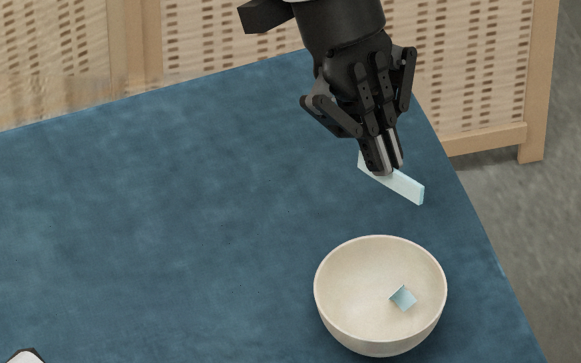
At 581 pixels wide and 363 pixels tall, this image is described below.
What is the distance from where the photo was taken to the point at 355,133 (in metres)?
2.712

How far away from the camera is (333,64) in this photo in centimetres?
269.7

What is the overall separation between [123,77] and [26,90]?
12.9 centimetres

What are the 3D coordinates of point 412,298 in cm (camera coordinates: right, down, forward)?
(10.9, 10.5, 279.0)

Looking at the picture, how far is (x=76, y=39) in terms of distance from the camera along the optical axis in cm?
342.5

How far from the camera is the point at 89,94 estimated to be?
350.6 cm

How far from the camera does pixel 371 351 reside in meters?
2.723

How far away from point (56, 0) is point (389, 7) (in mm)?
408

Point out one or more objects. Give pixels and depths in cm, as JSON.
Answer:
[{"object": "beige bowl", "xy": [354, 281], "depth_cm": 279.6}]

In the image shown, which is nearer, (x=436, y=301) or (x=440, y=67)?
(x=436, y=301)

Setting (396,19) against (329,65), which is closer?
(329,65)

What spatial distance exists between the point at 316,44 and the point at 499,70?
100.9cm

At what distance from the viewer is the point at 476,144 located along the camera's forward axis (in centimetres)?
376.5

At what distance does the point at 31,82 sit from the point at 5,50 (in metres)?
0.075

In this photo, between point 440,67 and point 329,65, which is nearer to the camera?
point 329,65

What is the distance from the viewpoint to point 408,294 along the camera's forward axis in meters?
2.793

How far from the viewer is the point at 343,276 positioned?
278.9cm

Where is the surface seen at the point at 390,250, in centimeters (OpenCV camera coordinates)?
(8.9, 6.2, 278.7)
